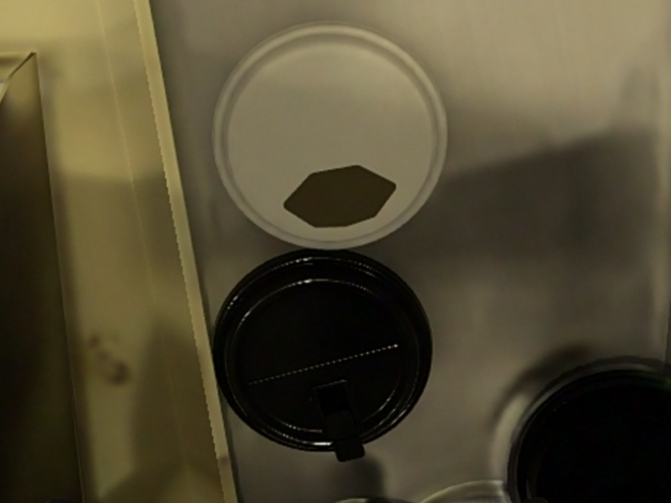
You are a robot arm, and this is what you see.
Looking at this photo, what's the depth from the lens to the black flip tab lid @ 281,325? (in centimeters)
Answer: 47.7 centimeters.
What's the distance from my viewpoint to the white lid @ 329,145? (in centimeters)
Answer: Close to 44.6 centimeters.
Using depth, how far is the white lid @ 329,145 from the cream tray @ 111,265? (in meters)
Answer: It's about 0.098 meters.
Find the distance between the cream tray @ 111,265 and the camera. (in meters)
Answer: Approximately 0.462 meters.
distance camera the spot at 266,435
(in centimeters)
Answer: Roughly 49.9 centimeters from the viewpoint.
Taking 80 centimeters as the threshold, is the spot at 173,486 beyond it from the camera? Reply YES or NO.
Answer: NO
